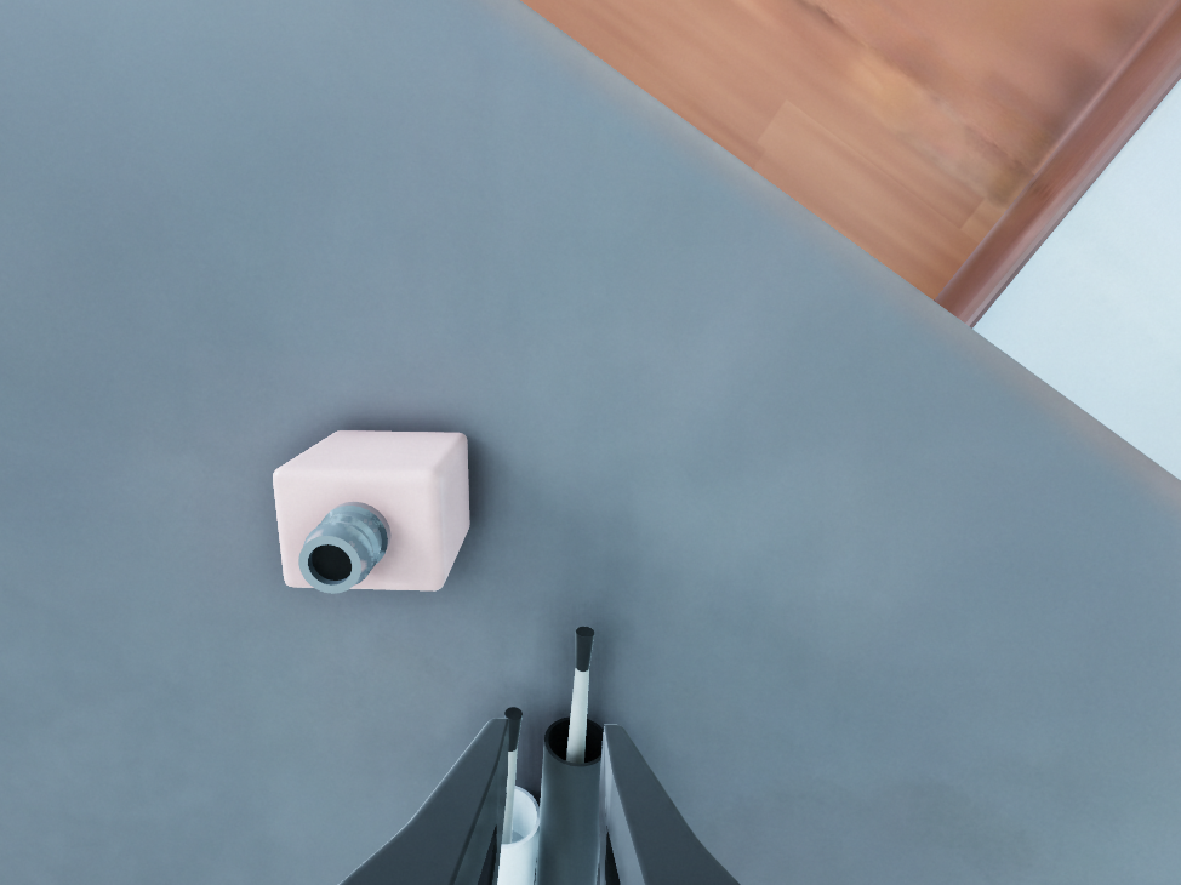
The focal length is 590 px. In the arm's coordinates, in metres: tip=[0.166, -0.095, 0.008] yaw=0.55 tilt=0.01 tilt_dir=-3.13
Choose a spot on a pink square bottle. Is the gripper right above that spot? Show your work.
Pink square bottle: pixel (365, 527)
Where the gripper would land: (563, 594)
Gap right in the image ≈ -0.036 m
Gap up in the image ≈ 0.034 m
Image right, in the arm's axes = (cos(yaw), sin(yaw)) = (cos(0.55), sin(0.55)) = (0.853, 0.523)
Image up, in the arm's axes = (-sin(yaw), cos(yaw)) = (-0.523, 0.853)
Move = gap right × image right + gap up × image up = -0.036 × (0.853, 0.523) + 0.034 × (-0.523, 0.853) = (-0.048, 0.010) m
Target = tip + move = (0.166, -0.095) + (-0.048, 0.010) = (0.118, -0.085) m
Length of the move = √((-0.048)² + 0.010²) = 0.049 m
Lined up (within 0.02 m)? 0.049 ≥ 0.02, so no
